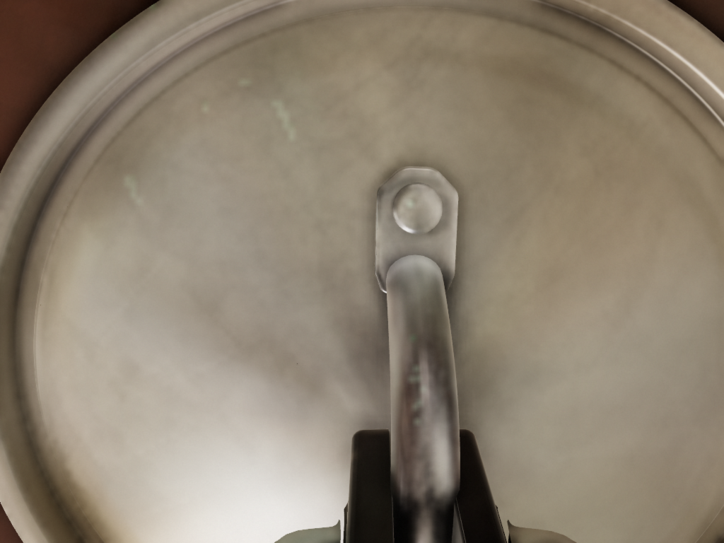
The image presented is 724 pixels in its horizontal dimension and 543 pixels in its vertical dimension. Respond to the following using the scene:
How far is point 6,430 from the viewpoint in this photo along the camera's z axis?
0.564 feet

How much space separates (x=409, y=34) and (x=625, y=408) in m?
0.091

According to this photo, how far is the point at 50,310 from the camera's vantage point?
6.57 inches

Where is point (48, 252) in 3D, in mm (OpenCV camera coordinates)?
(-67, -4, 164)

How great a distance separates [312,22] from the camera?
148mm

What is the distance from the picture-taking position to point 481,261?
153 millimetres

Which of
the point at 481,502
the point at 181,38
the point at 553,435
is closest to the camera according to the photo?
the point at 481,502

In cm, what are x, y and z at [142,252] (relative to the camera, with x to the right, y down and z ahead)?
(-4.5, -0.4, 15.8)

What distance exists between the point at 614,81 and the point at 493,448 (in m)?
0.079

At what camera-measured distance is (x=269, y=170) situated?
0.495ft

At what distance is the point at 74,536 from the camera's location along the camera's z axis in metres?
0.187

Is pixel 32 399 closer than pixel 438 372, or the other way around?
pixel 438 372

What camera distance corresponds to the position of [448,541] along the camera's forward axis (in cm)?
12.2

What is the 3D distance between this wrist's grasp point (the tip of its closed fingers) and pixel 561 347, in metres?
0.041

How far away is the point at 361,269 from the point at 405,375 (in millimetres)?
33

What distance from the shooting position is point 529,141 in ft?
0.492

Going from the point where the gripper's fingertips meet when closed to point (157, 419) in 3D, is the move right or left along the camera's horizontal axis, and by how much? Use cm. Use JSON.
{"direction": "left", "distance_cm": 5.4}

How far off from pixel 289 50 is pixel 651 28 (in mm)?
68

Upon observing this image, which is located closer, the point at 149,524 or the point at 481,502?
the point at 481,502

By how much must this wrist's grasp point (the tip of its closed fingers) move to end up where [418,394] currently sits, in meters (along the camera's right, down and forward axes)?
(0.000, -0.018, -0.023)

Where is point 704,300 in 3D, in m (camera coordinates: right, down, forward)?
(0.072, 0.006, 0.162)

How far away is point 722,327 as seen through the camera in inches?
6.48

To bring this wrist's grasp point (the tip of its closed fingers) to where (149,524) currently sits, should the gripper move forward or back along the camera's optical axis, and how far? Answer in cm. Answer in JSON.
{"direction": "forward", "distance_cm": 3.5}

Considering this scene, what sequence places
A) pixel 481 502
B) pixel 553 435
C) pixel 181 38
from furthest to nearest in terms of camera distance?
1. pixel 553 435
2. pixel 181 38
3. pixel 481 502

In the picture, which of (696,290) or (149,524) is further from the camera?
(149,524)

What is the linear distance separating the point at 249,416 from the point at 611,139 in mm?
94
